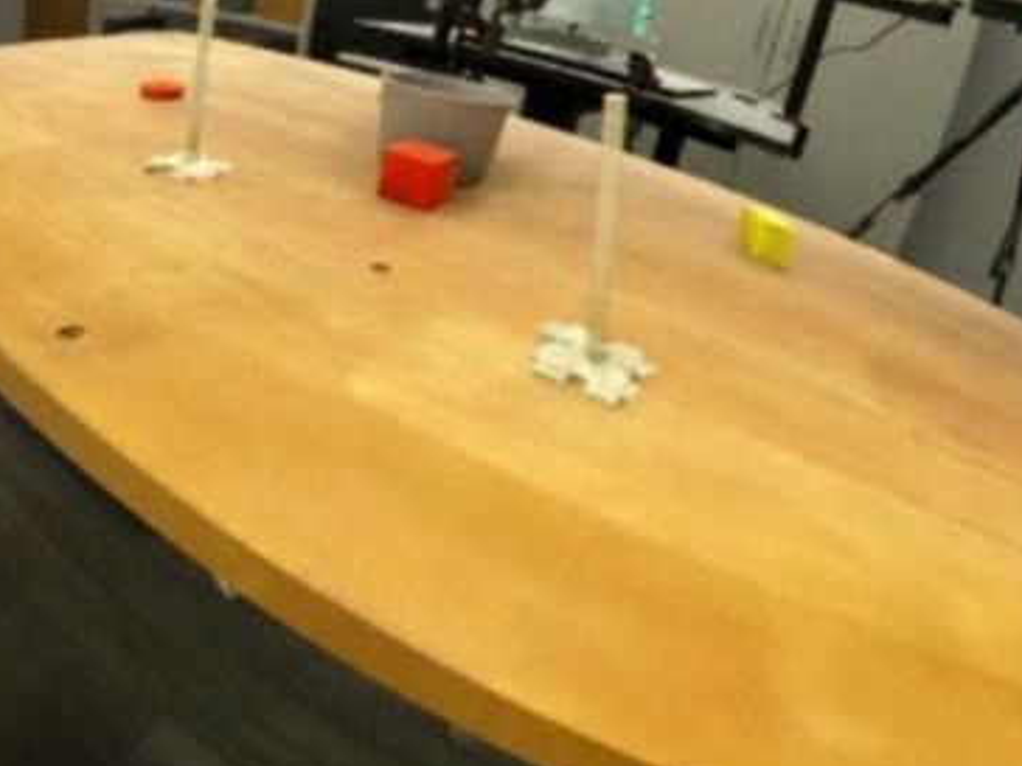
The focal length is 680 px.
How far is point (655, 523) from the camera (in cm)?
18.5
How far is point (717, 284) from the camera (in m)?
0.38
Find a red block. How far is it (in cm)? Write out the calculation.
Location: (405, 186)
Edges: (382, 167), (454, 185)
Apparent size = √((454 − 382)² + (185 − 167)²) = 74 px
Actual size ≈ 4.2 cm
Distance from the camera = focal length × actual size ÷ apparent size = 680 × 4.2 ÷ 74 = 38.6 cm
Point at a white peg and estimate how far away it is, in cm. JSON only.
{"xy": [200, 169], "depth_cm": 34.2}
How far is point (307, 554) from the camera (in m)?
0.15
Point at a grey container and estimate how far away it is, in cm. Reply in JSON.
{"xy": [467, 133], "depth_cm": 39.0}
